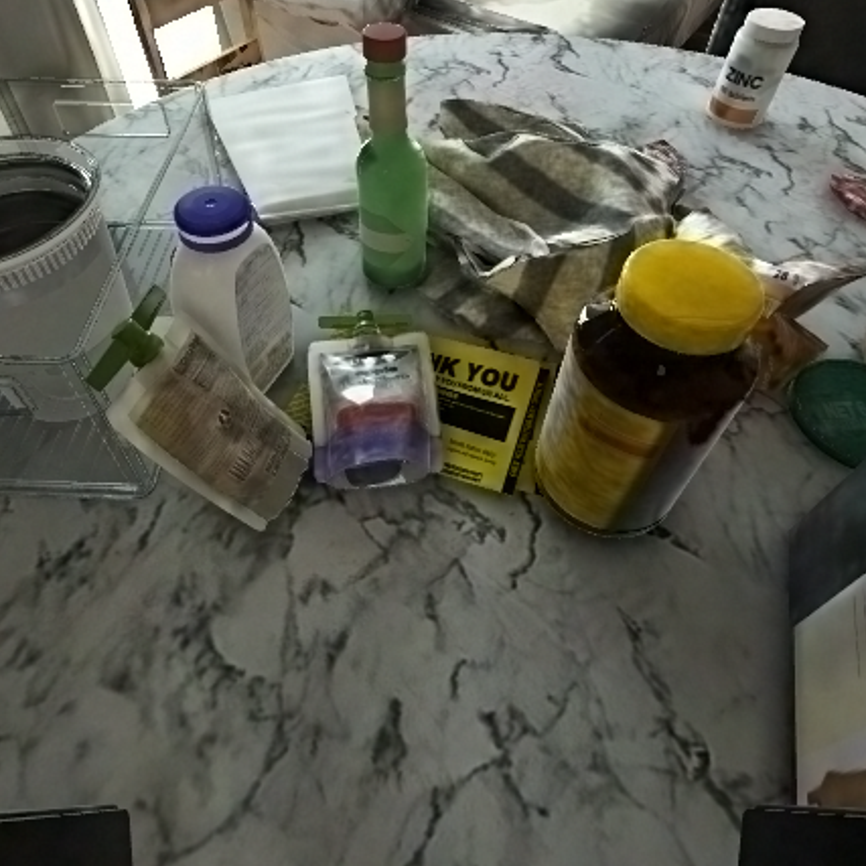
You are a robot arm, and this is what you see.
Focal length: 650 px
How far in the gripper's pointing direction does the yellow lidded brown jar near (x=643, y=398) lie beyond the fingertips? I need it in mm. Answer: Approx. 196 mm.
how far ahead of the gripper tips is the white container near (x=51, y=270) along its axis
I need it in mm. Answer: Approx. 259 mm.
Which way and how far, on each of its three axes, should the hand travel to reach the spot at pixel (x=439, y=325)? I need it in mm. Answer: Right: 31 mm / up: 18 mm / forward: 397 mm.
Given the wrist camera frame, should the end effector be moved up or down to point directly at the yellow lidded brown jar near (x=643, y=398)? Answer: Up.
